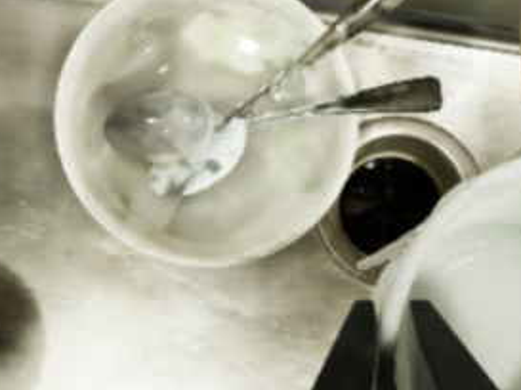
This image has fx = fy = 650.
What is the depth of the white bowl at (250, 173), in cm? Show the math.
Actual size: about 16.7 cm
Opposite edges: (55, 118), (358, 118)
Size in pixels = 358 - 55 = 303 px
Distance from the camera = focal length * actual size / size in pixels = 650 * 16.7 / 303 = 35.8 cm
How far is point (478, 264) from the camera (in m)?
0.196
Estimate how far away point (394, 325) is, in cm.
12.6
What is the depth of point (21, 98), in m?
0.411
